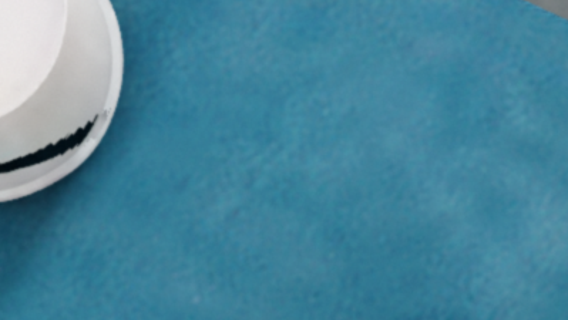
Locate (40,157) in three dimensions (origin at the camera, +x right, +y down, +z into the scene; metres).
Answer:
(-0.064, -0.001, 0.909)

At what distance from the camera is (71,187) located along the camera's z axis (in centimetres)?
90.9

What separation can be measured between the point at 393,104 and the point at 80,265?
9.3 centimetres

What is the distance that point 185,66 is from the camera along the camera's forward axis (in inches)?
35.91

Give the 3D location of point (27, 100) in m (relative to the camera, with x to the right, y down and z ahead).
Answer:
(-0.062, -0.014, 0.825)

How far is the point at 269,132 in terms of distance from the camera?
91.1 cm

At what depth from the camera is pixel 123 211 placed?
2.979ft

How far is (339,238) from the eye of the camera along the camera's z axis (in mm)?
908

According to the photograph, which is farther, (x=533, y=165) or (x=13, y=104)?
(x=533, y=165)

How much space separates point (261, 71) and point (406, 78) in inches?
1.52

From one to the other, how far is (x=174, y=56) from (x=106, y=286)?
0.209 feet

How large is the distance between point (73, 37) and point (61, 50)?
11 mm

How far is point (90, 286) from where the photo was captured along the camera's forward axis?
2.972 ft

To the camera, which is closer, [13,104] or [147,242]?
[13,104]

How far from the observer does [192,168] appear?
35.80 inches

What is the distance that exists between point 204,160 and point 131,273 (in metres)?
0.036

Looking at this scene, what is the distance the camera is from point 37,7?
831 mm

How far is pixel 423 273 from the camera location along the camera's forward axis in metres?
0.907

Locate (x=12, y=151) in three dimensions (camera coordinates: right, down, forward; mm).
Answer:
(-68, -2, 859)

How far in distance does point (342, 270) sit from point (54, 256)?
7.6 centimetres
